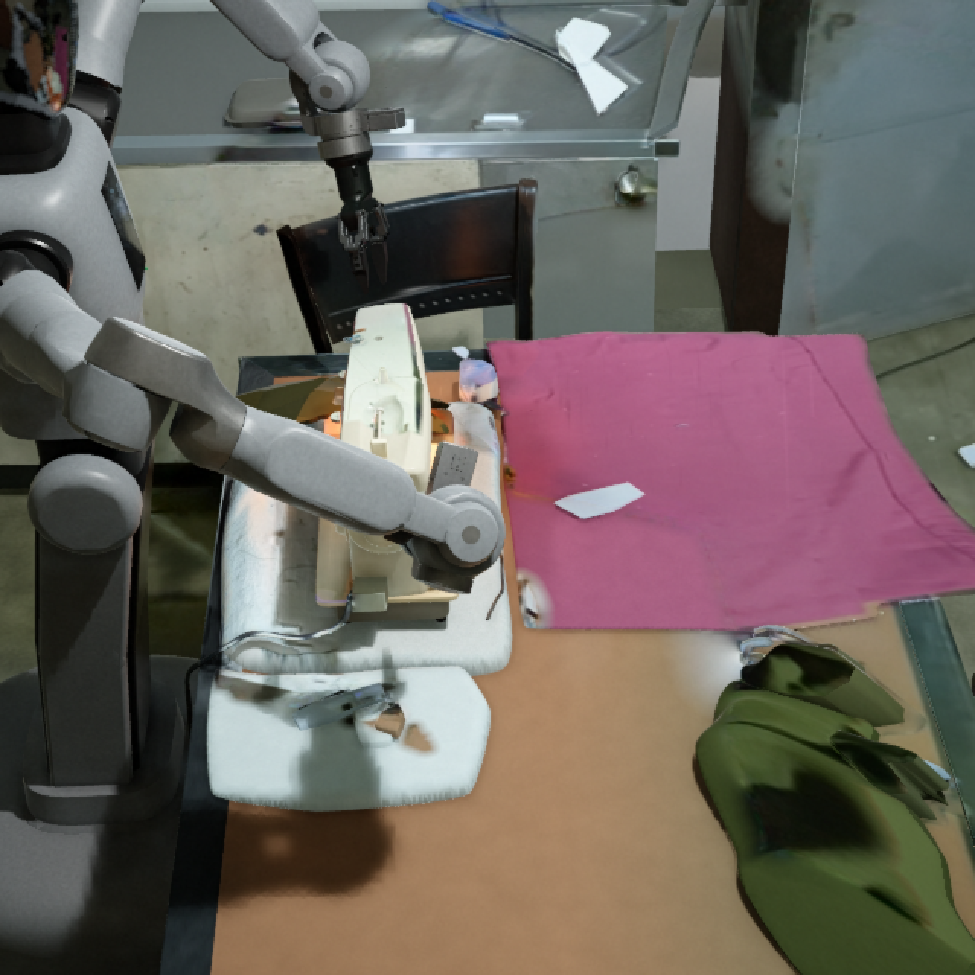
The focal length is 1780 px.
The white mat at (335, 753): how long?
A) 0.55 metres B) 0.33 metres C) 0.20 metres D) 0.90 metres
B)
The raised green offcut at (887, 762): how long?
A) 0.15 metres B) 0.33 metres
A)
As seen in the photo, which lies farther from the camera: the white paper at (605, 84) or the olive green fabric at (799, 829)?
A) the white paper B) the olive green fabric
A)
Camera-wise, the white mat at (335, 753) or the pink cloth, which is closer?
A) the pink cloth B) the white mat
B)
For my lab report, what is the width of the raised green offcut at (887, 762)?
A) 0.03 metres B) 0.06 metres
B)
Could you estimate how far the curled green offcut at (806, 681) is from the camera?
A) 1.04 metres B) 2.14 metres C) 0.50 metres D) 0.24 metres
B)
